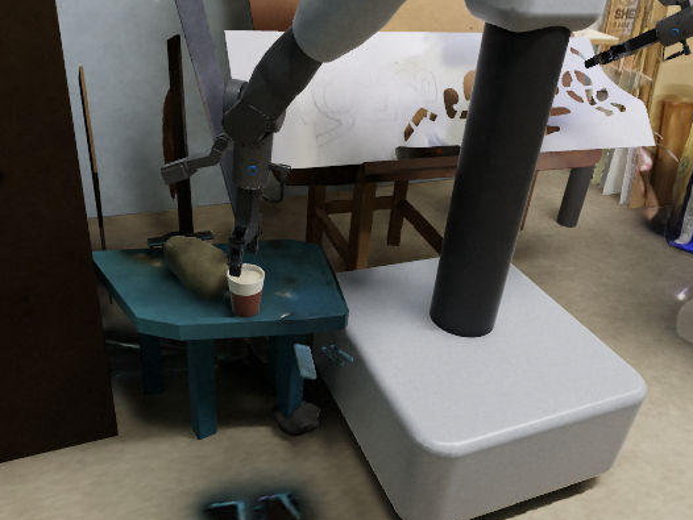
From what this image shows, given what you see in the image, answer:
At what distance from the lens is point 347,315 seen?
108.3 cm

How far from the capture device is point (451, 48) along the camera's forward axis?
4.734ft

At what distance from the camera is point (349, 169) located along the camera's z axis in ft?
4.288

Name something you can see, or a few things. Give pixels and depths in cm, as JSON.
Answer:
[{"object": "tan lumpy block", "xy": [202, 271], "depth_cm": 103.4}]

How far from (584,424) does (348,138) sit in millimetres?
719

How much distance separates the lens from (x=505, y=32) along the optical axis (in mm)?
904

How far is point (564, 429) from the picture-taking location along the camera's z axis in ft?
3.394

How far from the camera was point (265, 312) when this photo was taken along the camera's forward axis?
3.479 feet

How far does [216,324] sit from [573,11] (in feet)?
2.378

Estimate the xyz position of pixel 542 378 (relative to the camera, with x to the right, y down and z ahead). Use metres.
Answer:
(0.345, 0.209, 1.096)

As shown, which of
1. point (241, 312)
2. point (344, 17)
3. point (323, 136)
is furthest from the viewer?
point (323, 136)

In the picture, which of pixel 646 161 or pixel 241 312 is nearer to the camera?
pixel 241 312

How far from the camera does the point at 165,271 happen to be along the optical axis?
1.141 metres

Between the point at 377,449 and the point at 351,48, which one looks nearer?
the point at 351,48

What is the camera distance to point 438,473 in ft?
3.170

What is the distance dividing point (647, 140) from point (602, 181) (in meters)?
0.951

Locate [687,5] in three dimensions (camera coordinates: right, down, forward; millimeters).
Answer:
(669, -500, 1214)

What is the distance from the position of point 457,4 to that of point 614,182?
1295 mm
